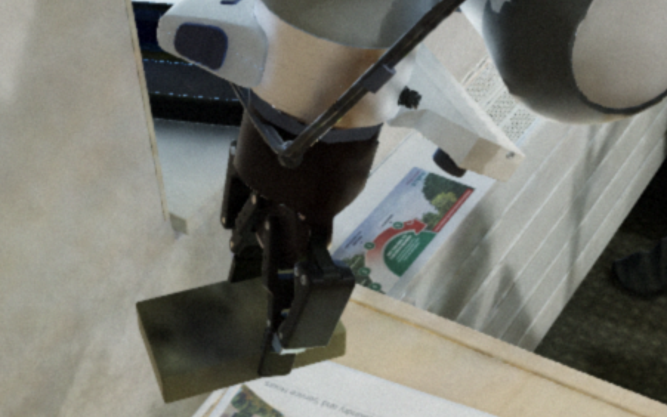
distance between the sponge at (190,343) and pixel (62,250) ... 21.1cm
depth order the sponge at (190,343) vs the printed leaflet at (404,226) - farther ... the printed leaflet
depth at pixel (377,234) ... 115.0cm
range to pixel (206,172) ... 97.0cm
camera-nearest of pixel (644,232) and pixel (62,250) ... pixel (62,250)
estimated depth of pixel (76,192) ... 82.1cm
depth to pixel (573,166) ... 146.2cm
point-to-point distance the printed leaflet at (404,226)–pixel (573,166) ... 39.5cm
